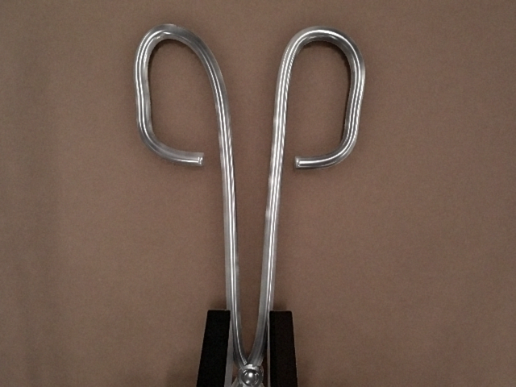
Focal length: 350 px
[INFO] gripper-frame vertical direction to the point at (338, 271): up
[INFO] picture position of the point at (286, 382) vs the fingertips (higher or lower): lower
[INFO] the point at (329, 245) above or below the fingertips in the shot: above
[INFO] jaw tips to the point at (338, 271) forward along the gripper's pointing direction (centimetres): 1.5
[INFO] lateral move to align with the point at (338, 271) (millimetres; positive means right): +31
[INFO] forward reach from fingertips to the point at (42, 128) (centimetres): 4.0
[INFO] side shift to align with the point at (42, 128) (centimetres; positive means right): -7.3
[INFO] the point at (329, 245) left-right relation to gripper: right
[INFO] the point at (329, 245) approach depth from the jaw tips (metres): 0.020
